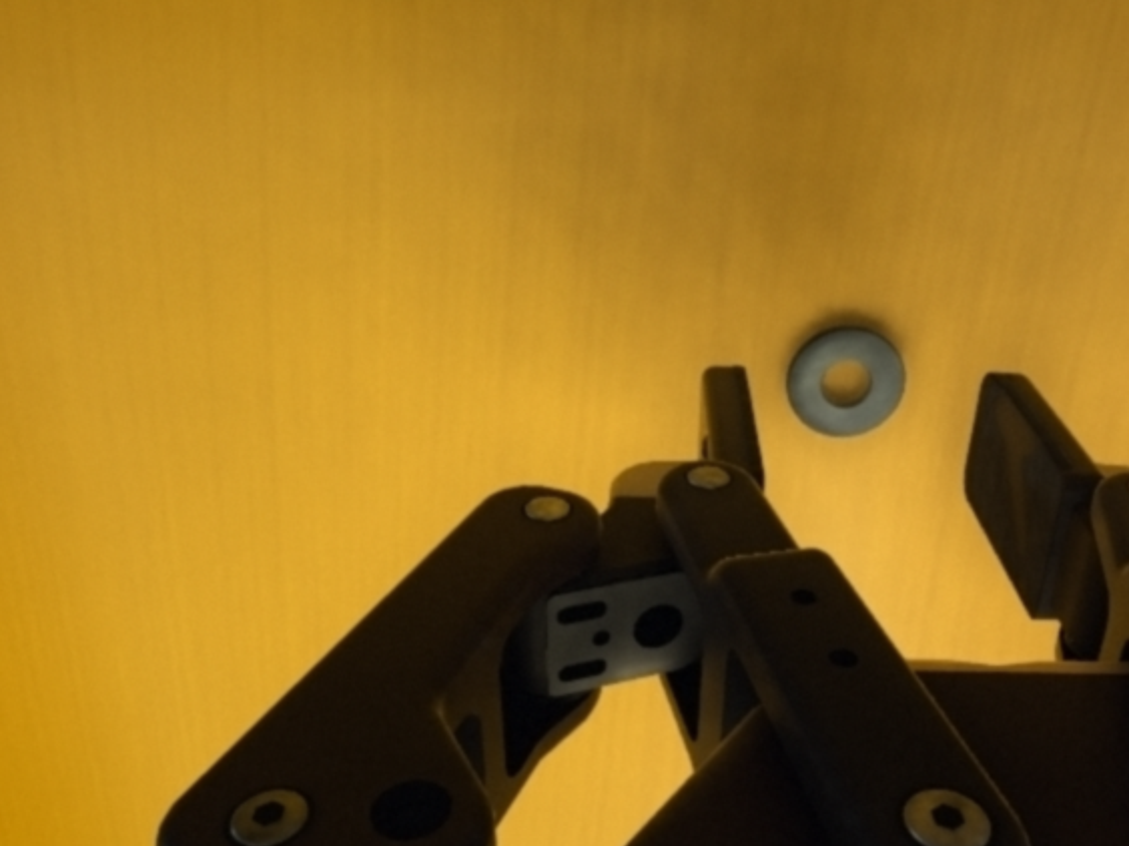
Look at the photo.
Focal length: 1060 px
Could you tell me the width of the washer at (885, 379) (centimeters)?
2.0
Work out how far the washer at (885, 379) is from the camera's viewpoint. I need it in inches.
7.1
